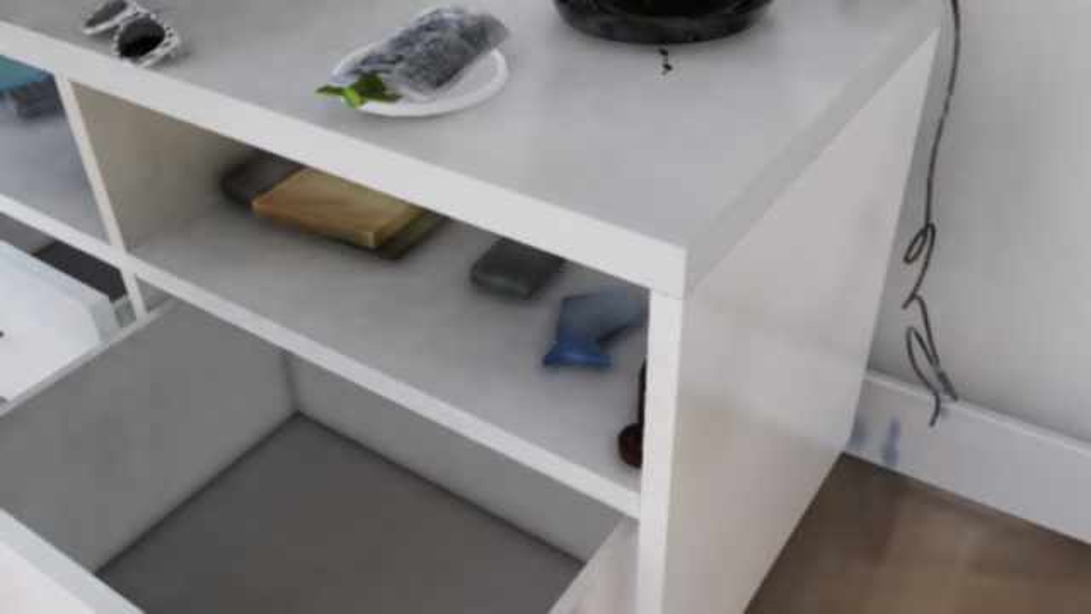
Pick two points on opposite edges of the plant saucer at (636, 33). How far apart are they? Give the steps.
Real size: about 14.3 cm
Opposite edges: (564, 22), (759, 22)
Size in pixels = 759 - 564 = 195 px
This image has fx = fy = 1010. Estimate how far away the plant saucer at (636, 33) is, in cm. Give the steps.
Distance from the camera = focal length * real size / size in pixels = 1010 * 14.3 / 195 = 74.1 cm
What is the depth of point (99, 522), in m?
0.925
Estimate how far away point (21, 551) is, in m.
0.662
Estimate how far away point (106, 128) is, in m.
0.822
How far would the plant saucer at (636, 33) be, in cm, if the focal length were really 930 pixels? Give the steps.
Distance from the camera = focal length * real size / size in pixels = 930 * 14.3 / 195 = 68.2 cm
